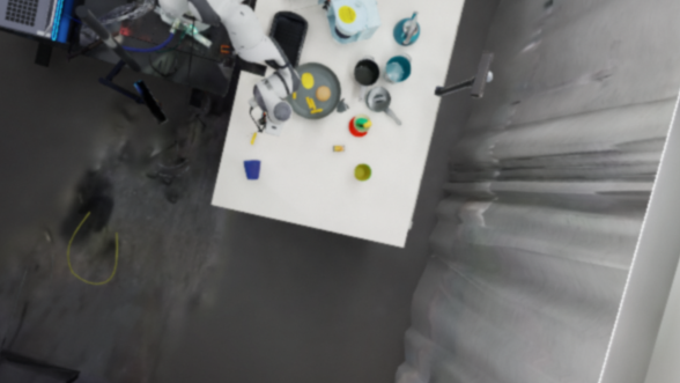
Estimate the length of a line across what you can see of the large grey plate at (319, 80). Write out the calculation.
Actual size ≈ 25.2 cm
Edges: (306, 119), (323, 64)
Apparent size = sqrt((323 - 306)^2 + (119 - 64)^2) = 58 px
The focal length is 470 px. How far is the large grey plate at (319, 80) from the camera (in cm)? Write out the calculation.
Distance = focal length * actual size / apparent size = 470 * 25.2 / 58 = 204.2 cm
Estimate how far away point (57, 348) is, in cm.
280.5
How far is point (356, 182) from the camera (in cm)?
217.8
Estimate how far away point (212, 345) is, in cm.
290.6
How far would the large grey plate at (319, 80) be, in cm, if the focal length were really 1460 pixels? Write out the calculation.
Distance = focal length * actual size / apparent size = 1460 * 25.2 / 58 = 634.3 cm
